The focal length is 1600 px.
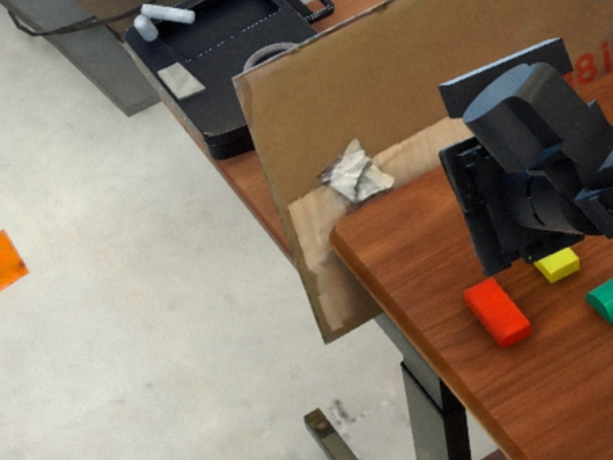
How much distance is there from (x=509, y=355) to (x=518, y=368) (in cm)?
1.6

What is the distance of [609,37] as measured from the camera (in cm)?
151.6

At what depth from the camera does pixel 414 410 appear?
1610 mm

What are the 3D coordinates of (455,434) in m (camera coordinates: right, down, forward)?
(0.145, 0.200, 1.559)

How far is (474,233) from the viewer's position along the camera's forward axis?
46.26 inches

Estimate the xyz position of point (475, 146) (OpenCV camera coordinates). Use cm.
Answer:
(12.3, -6.1, 116.7)

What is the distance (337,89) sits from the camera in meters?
1.403

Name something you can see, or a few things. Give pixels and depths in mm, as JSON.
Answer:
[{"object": "crumpled white wrapper", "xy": [351, 179], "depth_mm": 1441}, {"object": "green half-cylinder", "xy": [612, 305], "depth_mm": 1313}, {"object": "red block", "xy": [497, 303], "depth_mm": 1333}]

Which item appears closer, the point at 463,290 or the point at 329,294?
the point at 463,290

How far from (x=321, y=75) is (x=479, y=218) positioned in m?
0.272

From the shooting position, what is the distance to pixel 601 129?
41.20 inches

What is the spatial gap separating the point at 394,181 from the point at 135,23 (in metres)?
0.437

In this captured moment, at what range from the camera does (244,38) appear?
69.47 inches

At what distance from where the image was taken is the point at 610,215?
101.0 cm

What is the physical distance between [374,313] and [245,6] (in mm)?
464

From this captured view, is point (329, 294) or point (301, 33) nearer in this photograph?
point (329, 294)

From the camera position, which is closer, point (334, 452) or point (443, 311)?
point (443, 311)

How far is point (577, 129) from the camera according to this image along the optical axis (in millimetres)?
1035
